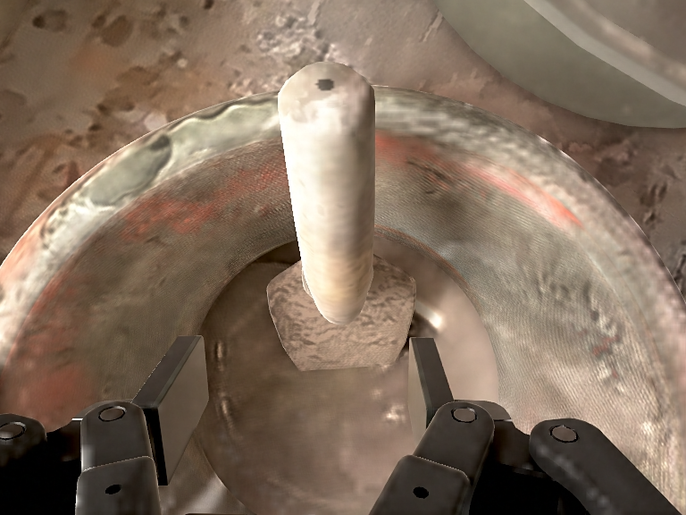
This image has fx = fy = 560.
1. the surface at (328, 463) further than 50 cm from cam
nope
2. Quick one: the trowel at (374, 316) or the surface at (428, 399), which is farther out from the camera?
the trowel at (374, 316)
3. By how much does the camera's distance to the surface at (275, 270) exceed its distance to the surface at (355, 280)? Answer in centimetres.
12.8 cm
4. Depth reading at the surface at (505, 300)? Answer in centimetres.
29.8 cm
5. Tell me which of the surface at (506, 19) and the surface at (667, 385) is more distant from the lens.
the surface at (506, 19)
